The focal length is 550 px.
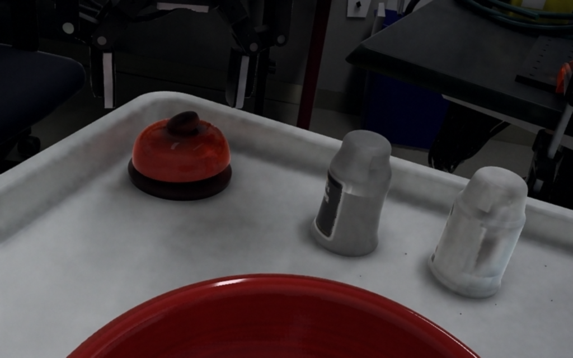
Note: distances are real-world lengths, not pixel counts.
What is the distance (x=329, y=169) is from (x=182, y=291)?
148 mm

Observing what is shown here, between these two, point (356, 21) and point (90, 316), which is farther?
point (356, 21)

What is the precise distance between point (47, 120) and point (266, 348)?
191.7 cm

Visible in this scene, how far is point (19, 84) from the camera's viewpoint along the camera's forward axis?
124.5 cm

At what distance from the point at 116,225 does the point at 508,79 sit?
35.8cm

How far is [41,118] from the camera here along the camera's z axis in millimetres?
1248

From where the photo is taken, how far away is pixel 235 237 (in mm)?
337

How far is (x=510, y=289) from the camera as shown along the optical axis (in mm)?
332

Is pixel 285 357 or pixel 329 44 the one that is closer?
pixel 285 357

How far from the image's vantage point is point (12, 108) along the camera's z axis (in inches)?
45.52

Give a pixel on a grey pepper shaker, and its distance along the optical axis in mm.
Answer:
(348, 204), 321 mm

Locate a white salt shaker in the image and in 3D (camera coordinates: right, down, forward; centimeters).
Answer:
(479, 244), at (10.6, 3.6, 30.3)

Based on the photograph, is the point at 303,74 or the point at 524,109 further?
the point at 303,74

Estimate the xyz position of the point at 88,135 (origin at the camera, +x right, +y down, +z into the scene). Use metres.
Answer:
(-0.130, -0.029, 0.363)

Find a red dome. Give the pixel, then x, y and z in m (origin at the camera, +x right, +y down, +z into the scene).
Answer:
(178, 144), at (-0.070, -0.022, 0.355)

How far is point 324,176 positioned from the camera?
1.357ft

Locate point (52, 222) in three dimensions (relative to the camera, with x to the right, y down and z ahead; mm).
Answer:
(-137, 25, 324)

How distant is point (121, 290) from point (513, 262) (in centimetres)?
24.3

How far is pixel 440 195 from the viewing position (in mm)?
392

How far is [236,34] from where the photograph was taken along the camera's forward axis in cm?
34.5
